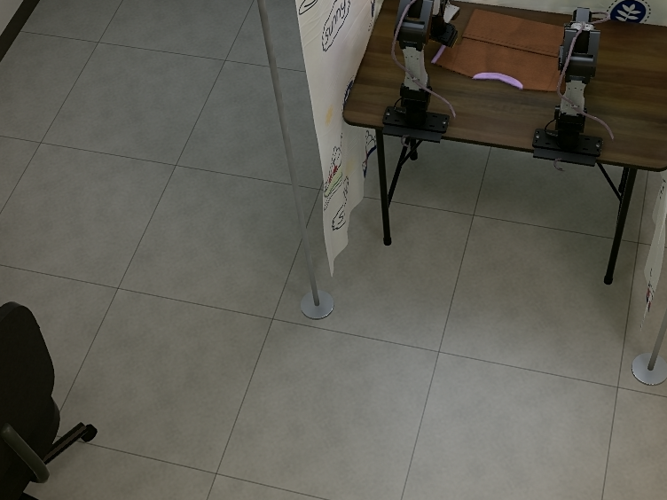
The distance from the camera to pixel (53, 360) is 12.1 feet.
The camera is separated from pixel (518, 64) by 10.8 feet.
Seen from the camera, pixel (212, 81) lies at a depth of 14.5 feet.
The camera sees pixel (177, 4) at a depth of 15.5 feet.
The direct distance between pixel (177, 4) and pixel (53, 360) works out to 6.1 feet.
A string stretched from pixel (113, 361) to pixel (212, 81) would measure 4.5 feet.
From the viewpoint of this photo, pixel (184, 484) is 11.0 feet away.
